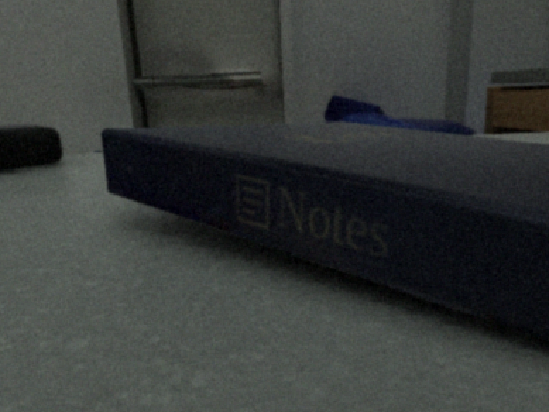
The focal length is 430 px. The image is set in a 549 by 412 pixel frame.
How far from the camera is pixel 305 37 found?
1.860m

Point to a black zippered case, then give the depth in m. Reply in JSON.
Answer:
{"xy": [6, 143], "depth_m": 0.474}

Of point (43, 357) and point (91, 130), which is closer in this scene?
point (43, 357)

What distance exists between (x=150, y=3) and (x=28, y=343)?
2081 mm

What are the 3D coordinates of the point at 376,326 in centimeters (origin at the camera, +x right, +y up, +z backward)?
(3.3, -4.0, -13.8)

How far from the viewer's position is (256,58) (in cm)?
200.9

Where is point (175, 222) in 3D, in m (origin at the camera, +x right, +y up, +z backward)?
(-0.060, -0.010, -0.266)

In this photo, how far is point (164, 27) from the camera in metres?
1.965

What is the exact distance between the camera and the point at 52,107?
191.5 centimetres

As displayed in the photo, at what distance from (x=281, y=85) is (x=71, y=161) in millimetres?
1614

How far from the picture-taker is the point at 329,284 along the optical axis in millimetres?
170

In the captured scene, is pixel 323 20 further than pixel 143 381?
Yes

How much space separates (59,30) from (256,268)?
201.2cm

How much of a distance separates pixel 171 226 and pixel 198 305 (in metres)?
0.106

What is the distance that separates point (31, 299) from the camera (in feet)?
0.564

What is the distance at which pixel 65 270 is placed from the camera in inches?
7.86

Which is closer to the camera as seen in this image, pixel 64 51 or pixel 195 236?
pixel 195 236

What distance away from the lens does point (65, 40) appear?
1.847m
